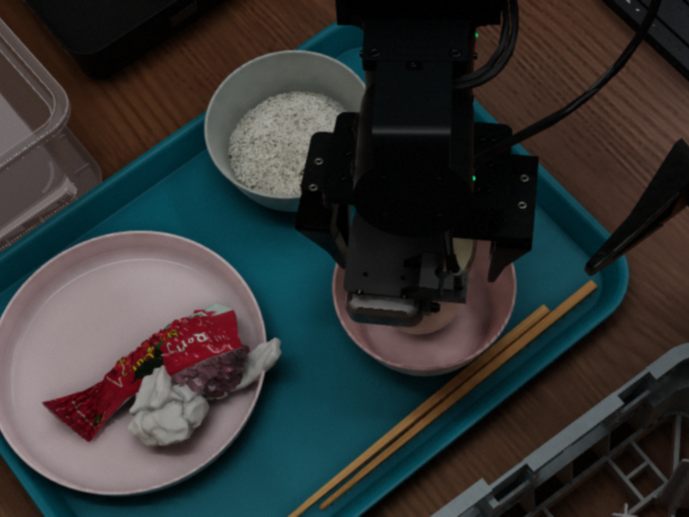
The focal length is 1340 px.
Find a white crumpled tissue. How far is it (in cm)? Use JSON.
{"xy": [166, 415], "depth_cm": 84.1}
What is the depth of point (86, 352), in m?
0.90
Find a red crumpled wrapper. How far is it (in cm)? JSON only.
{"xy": [198, 334], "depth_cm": 85.1}
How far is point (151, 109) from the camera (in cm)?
98.9
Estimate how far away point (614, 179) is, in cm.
94.2
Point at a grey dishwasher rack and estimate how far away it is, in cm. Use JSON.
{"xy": [674, 382], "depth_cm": 81.0}
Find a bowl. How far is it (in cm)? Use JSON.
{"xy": [249, 89], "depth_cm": 95.2}
